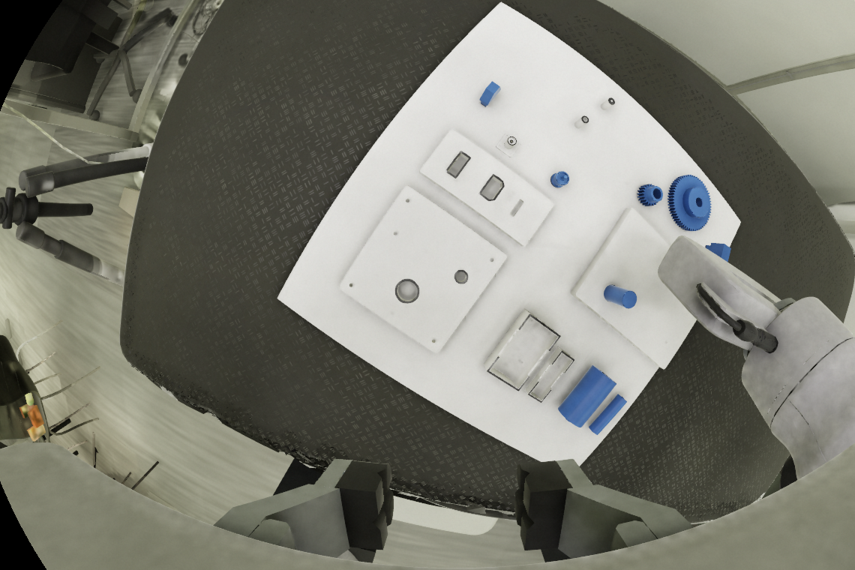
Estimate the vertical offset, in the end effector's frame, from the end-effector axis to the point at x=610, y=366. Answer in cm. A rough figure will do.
2 down

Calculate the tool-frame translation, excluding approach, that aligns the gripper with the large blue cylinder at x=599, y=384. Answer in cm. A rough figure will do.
14 to the right, 3 down

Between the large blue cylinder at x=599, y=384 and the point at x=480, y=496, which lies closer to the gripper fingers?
large blue cylinder at x=599, y=384

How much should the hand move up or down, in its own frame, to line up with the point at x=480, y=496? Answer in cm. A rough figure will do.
19 down

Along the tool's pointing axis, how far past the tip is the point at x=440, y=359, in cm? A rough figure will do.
24

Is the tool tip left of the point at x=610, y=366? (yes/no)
Yes

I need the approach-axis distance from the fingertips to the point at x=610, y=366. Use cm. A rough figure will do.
25

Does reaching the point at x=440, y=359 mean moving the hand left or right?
left

